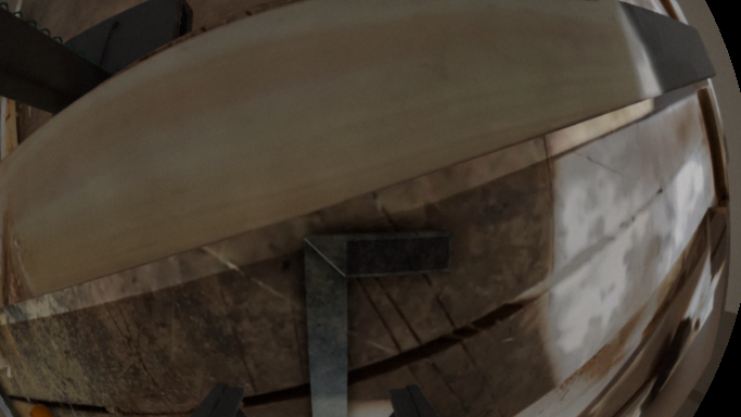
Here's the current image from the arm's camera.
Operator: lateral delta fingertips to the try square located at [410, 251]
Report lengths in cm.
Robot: 5.8 to the right
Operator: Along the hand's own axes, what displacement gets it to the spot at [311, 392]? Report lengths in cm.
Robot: 0.7 to the left / 5.7 down / 8.5 forward
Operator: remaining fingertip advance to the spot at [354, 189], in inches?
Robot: 0.4
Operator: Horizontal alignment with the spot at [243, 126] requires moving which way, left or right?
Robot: left
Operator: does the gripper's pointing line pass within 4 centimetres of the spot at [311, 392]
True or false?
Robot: false
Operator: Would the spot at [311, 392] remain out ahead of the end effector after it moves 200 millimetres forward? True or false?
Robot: false
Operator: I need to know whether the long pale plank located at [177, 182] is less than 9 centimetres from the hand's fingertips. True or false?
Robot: false
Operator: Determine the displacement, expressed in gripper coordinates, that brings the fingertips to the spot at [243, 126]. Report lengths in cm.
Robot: 3.1 to the left / 11.9 up / 1.0 forward
